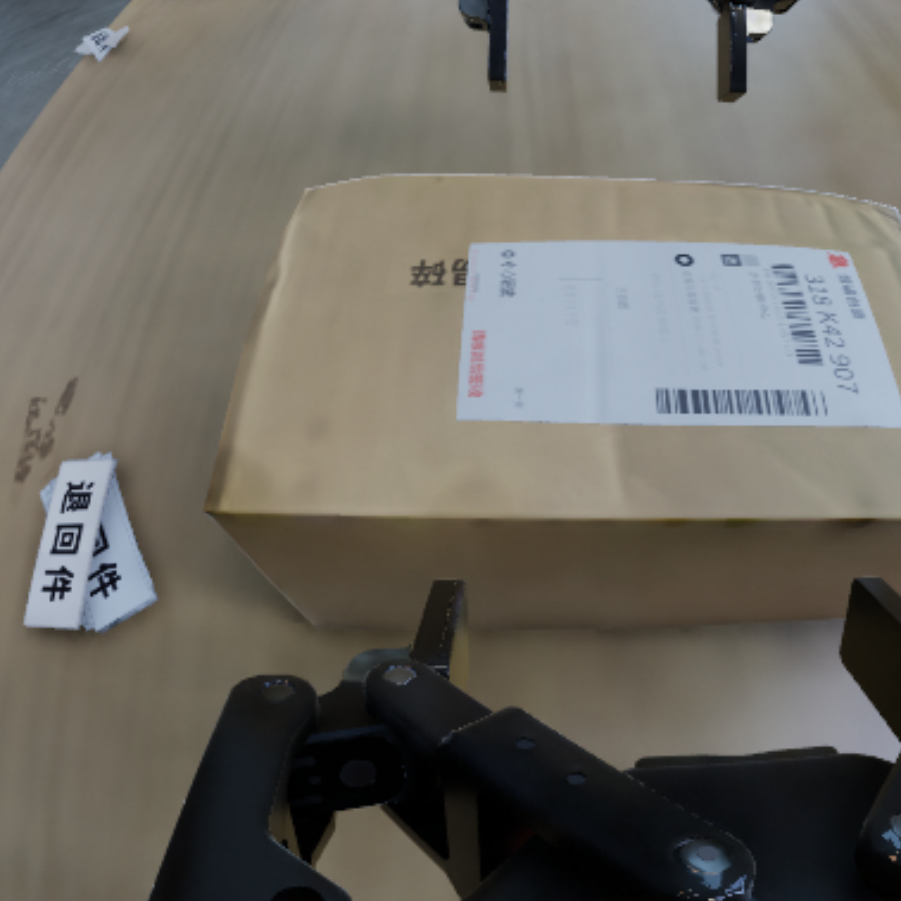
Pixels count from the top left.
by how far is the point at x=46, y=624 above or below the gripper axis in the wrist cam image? In the wrist camera image, the vertical offset of the point at x=46, y=624 from the gripper's pointing line is 0.054 metres down.
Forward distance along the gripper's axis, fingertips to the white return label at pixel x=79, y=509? In the pointing direction, the distance still to close between the jaws and the white return label at pixel x=79, y=509 is 0.117 metres.
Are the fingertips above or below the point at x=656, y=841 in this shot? In the shot, the fingertips are above the point at x=656, y=841.
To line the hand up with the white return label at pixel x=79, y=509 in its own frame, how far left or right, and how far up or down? Aligning the claw with the white return label at pixel x=79, y=509 in gripper coordinates takes 0.231 metres to the left and 0.016 metres down.
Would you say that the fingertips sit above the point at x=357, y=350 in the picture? No.
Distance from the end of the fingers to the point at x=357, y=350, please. The distance from the fingertips to the point at x=357, y=350 is 0.111 metres.
